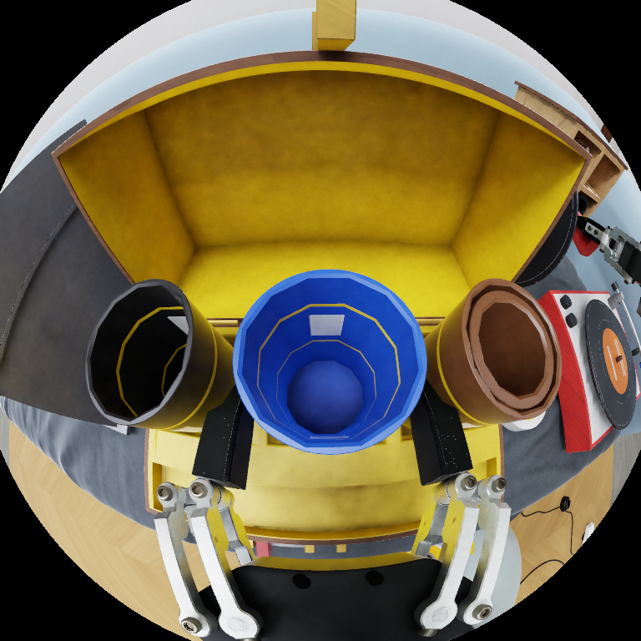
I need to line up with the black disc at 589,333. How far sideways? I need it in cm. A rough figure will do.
Right: 29 cm.
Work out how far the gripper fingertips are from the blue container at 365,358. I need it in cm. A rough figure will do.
Approx. 3 cm.
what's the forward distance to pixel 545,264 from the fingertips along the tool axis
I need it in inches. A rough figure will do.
Approx. 2 in.
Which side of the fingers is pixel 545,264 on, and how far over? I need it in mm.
Right: 179 mm.
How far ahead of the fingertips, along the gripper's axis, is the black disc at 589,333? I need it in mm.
Approx. 21 mm.
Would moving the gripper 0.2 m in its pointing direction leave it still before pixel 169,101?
No.
